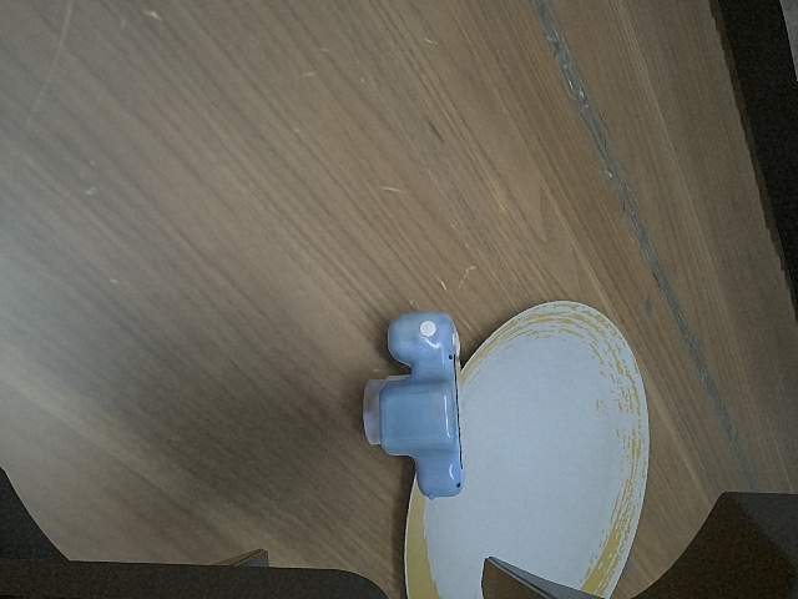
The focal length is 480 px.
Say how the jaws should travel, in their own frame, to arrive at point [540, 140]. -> Go 10.3 centimeters to the right, 10.8 centimeters up and 24.4 centimeters forward.
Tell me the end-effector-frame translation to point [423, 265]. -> The TCP reaches point [423, 265] after a tool-frame translation of 2.0 centimeters to the right, 4.6 centimeters up and 15.7 centimeters forward.
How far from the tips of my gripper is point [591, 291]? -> 29.4 centimeters away.
